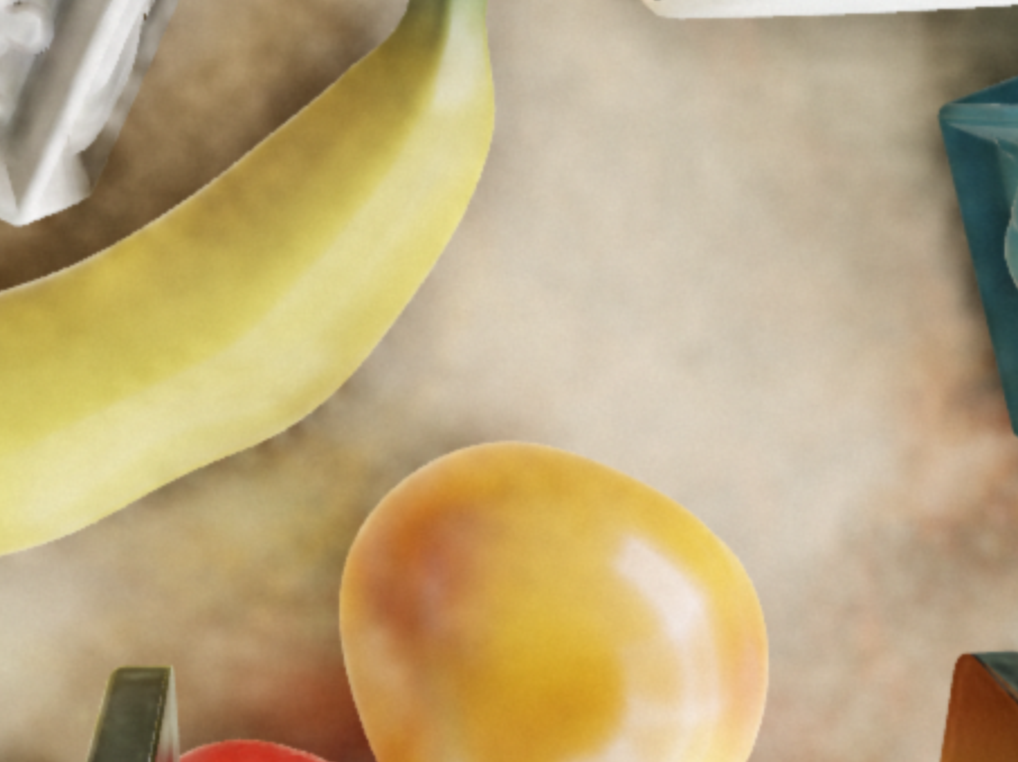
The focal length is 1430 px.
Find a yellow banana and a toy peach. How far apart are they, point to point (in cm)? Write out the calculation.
Yellow banana: at (219, 347), depth: about 18.9 cm
Toy peach: at (628, 684), depth: about 17.6 cm
Difference in the image plane: about 6.7 cm
Depth difference = 18.9 - 17.6 = 1.3 cm
Distance = sqrt(difference in the image plane^2 + depth difference^2) = sqrt(6.7^2 + 1.3^2) = 6.8 cm
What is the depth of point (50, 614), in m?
0.237
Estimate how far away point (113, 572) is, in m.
0.235
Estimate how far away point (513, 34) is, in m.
0.209
